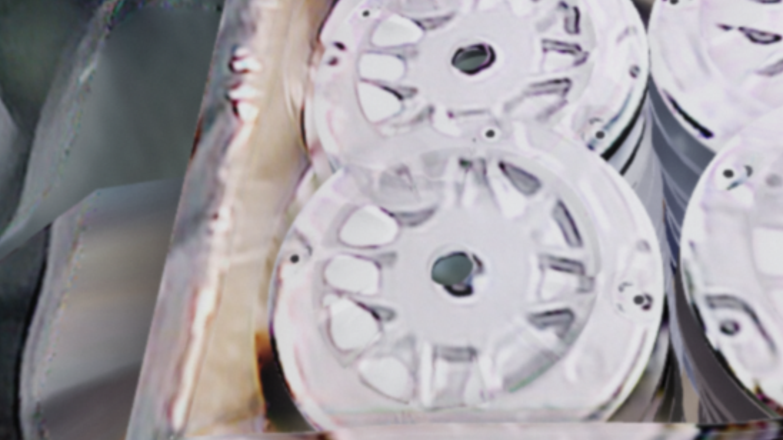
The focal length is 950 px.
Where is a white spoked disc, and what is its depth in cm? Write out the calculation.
Position in the image: (562, 303)
Endpoints: (271, 279), (664, 267)
Span in the image = sqrt((664 - 271)^2 + (279 - 267)^2) = 393 px
Actual span ≈ 13.8 cm
Distance from the camera = focal length * actual span / span in the image = 950 * 13.8 / 393 = 33.4 cm
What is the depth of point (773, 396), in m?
0.279
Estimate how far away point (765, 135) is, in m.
0.327
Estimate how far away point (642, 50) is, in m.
0.375
